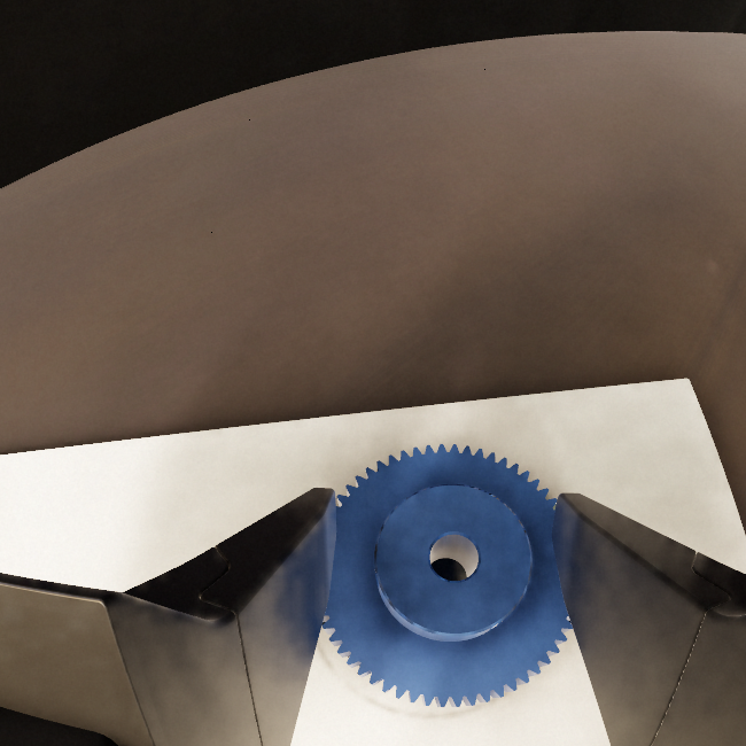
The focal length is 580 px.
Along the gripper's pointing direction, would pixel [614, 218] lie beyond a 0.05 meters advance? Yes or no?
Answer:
yes
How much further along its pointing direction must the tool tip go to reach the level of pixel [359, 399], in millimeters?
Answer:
61
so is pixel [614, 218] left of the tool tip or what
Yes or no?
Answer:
no
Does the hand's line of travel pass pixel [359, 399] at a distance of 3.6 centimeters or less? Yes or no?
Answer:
yes
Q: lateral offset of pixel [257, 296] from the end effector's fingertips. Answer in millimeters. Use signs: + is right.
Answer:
-57
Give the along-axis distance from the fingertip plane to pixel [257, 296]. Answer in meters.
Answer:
0.089
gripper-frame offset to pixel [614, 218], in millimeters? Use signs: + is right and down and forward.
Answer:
[74, -60, 125]
